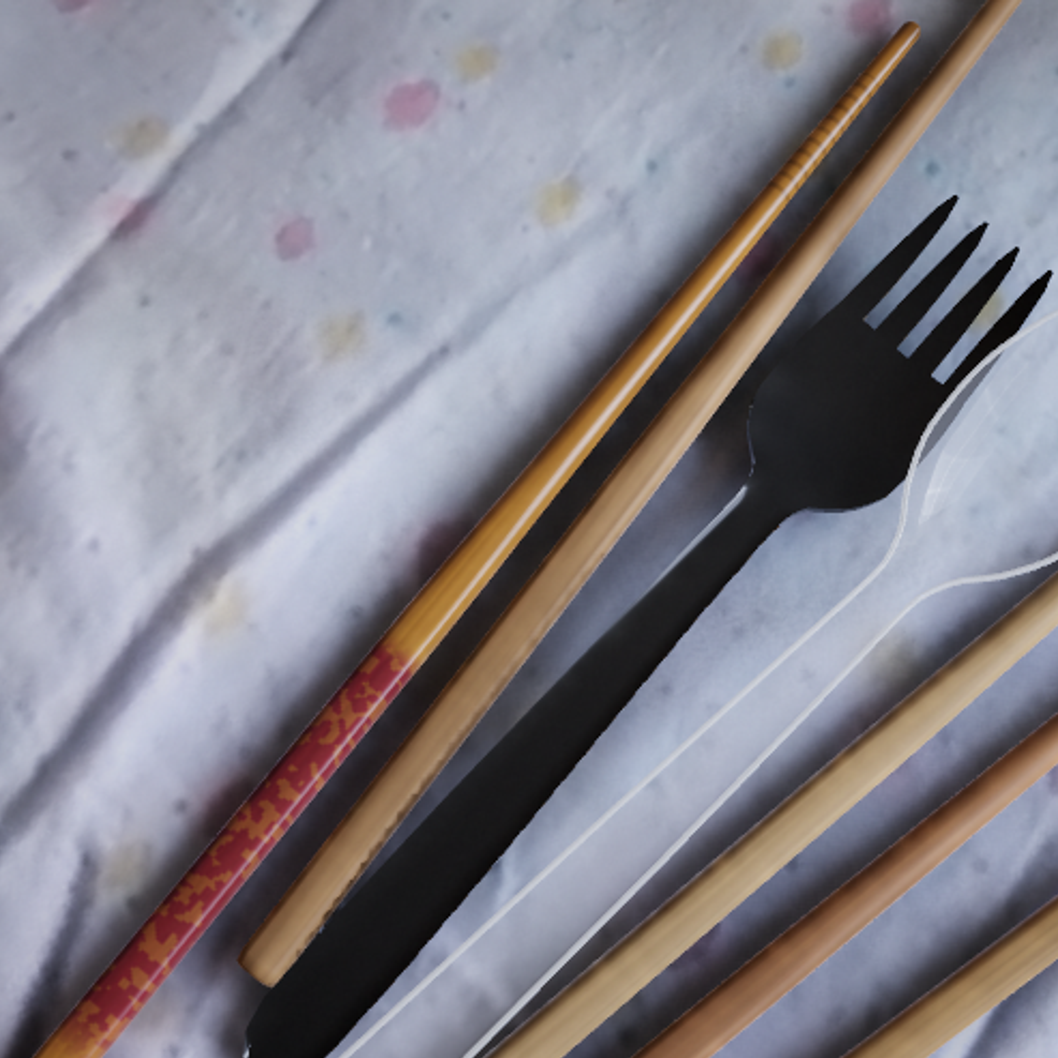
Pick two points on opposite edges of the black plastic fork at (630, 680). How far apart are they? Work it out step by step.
True size ≈ 14.3 cm
Edge pixels: (325, 1057), (899, 350)
Size in the image = √((899 - 325)² + (1057 - 350)²) = 911 px
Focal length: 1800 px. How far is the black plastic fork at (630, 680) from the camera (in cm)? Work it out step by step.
Depth = focal length × true size / size in the image = 1800 × 14.3 / 911 = 28.3 cm
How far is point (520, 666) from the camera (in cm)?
27.6
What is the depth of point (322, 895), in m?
0.26
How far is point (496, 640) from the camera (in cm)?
27.4
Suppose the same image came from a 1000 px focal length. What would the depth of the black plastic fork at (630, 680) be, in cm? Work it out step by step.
Depth = focal length × true size / size in the image = 1000 × 14.3 / 911 = 15.7 cm
